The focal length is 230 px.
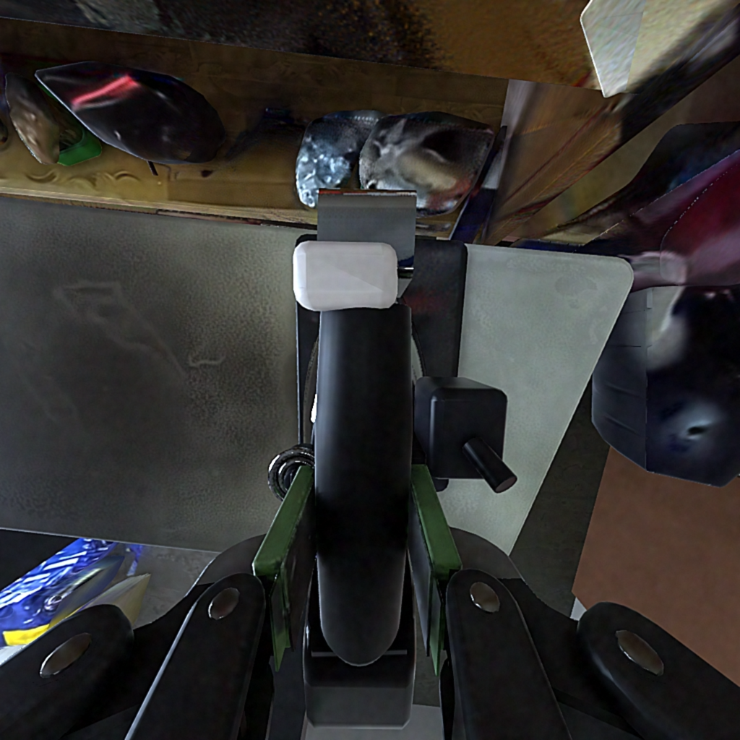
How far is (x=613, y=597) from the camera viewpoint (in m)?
0.924

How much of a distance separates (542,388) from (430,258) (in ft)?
0.487

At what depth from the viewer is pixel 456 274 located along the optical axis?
18.3 cm

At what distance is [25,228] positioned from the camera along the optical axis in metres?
0.187

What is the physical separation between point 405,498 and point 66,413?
31.4 cm

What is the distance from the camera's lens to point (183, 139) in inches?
15.71

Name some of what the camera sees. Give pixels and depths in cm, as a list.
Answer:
- flat black packet (145, 131): 37.7 cm

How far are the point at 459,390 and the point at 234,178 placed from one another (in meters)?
0.644

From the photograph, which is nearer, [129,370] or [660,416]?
[129,370]

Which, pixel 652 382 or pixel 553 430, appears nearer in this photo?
pixel 553 430

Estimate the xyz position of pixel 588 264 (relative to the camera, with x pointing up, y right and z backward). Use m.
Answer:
(0.087, 0.180, -0.189)

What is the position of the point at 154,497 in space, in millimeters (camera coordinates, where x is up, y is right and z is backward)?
(-119, -202, -215)

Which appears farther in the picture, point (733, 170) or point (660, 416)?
point (660, 416)

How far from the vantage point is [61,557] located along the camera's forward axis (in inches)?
33.05

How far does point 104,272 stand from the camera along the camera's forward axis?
19.1 cm

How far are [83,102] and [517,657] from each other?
0.729 metres

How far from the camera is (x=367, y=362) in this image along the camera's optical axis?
5.8cm

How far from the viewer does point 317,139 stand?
454 mm
